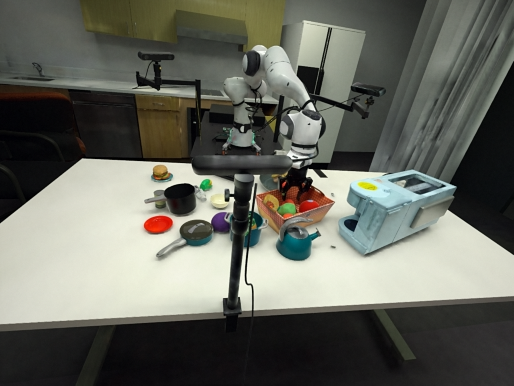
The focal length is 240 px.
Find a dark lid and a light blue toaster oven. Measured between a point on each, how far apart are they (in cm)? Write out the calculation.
Dark lid: at (192, 232), depth ≈ 79.0 cm
Light blue toaster oven: at (380, 203), depth ≈ 74.4 cm
Offset in the image plane ≈ 60.2 cm
Depth offset = 79.0 - 74.4 = 4.6 cm
Total distance = sqrt(offset in the image plane^2 + depth offset^2) = sqrt(60.2^2 + 4.6^2) = 60.4 cm
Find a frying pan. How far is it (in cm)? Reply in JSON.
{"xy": [178, 243], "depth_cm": 75.6}
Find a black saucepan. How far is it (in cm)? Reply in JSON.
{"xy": [180, 204], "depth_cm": 88.3}
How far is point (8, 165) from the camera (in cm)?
166.2
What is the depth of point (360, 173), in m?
1.495
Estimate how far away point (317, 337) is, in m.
1.348
